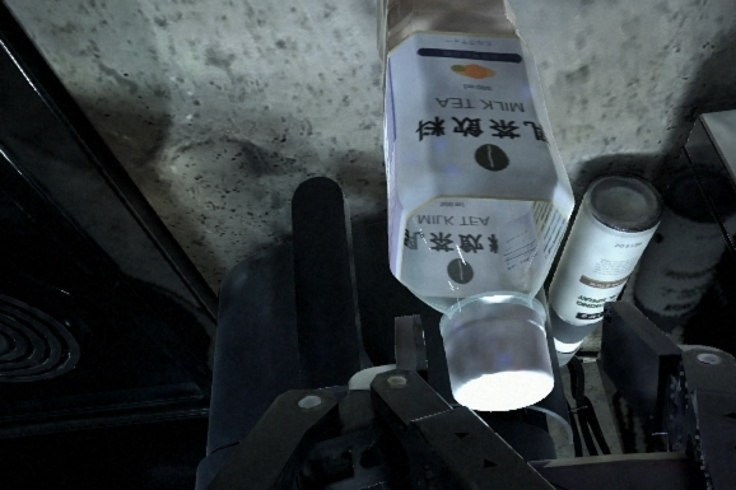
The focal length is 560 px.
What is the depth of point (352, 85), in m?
0.325
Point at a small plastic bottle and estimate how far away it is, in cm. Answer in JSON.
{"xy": [450, 237], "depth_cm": 17.0}
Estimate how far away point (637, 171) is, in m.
0.400
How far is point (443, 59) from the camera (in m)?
0.203
